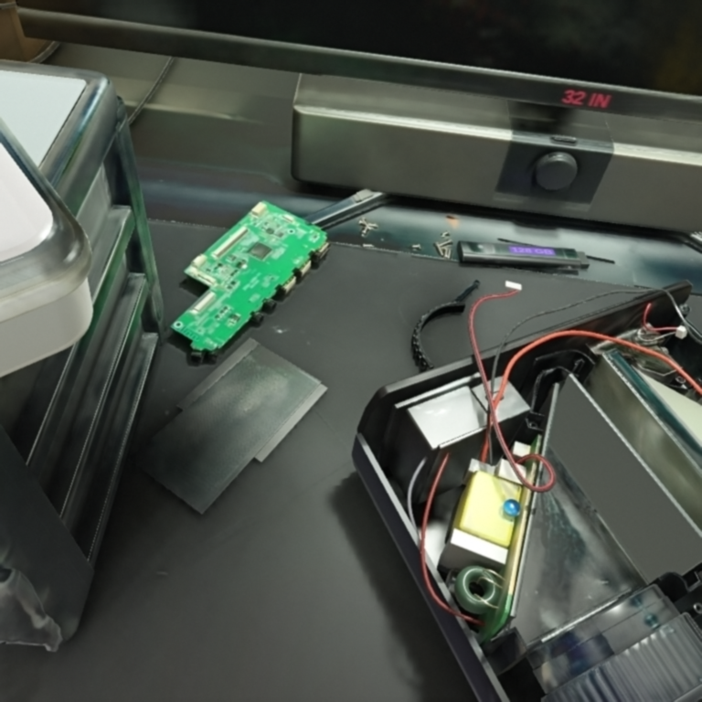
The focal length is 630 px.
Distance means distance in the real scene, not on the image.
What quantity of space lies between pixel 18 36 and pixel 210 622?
50.9 centimetres

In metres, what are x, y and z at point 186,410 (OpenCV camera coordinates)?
(-0.089, 0.032, 0.340)

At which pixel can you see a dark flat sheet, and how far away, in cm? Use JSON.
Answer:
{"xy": [198, 443], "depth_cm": 32.9}

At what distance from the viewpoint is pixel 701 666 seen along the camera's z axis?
0.714 ft

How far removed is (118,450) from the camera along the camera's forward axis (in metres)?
0.314

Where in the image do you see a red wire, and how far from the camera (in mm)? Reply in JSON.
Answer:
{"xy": [506, 372], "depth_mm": 283}

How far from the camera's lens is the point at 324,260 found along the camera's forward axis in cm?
42.9

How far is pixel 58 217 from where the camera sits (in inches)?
5.82

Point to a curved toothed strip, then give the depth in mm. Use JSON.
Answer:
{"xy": [420, 357], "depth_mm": 374}

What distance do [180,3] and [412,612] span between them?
360 millimetres

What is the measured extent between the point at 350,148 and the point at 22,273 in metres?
0.332

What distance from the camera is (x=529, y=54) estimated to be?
1.254 ft

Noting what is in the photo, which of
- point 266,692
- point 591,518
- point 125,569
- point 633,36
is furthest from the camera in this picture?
point 633,36

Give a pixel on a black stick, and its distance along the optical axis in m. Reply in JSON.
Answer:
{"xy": [497, 249], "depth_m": 0.440}

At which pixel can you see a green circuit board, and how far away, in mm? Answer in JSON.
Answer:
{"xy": [275, 251], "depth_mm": 410}

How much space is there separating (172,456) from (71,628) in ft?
0.293

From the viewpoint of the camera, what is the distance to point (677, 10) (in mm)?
357

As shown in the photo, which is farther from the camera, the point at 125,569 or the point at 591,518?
the point at 591,518

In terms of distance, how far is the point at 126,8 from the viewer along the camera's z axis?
37.9cm

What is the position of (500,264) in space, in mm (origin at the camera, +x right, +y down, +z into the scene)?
(103, -60, 437)

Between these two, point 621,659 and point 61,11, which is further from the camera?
point 61,11

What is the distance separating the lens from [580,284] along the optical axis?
0.438 m
